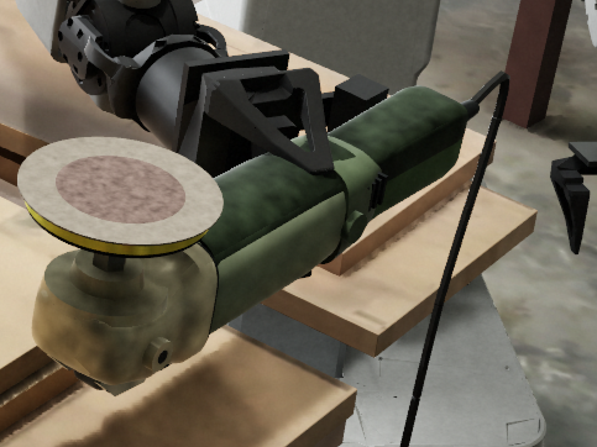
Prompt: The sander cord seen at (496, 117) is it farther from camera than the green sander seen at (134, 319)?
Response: yes

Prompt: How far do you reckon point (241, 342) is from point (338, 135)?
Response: roughly 0.4 feet

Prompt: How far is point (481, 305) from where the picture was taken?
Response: roughly 9.4 feet

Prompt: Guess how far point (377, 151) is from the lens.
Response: roughly 5.0 feet

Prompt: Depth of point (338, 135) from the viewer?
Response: roughly 5.0 feet

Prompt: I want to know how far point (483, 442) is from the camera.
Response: roughly 8.7 feet

